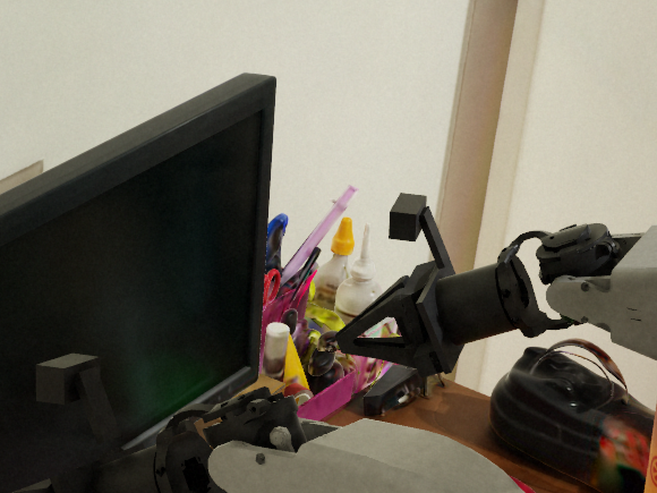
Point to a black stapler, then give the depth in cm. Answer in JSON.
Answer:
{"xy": [381, 392], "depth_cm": 252.3}

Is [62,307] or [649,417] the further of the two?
[649,417]

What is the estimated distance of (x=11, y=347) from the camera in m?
2.03

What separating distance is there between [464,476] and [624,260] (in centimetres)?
55.7

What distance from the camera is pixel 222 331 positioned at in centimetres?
229.3

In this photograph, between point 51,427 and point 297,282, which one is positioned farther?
point 297,282

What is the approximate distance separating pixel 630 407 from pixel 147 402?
47.2 cm

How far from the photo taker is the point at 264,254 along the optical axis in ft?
7.58

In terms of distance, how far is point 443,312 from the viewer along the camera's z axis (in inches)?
90.89

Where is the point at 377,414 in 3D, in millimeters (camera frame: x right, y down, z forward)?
(44, 149, 2521)

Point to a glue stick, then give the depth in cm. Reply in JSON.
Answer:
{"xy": [271, 358], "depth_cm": 244.1}

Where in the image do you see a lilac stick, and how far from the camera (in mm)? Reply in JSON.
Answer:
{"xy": [326, 219], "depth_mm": 2510}

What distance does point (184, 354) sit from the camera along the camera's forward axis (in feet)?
7.38

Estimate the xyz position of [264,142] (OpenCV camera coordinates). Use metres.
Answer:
(-0.051, -0.083, 2.259)

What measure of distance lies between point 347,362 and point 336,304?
0.178ft

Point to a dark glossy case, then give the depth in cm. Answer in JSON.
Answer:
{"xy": [545, 414], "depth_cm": 247.5}

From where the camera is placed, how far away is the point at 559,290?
2.26m

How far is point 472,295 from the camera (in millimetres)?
2300

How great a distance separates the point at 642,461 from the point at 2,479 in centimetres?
62.1

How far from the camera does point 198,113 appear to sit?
216.4 cm

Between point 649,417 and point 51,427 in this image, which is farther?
point 649,417
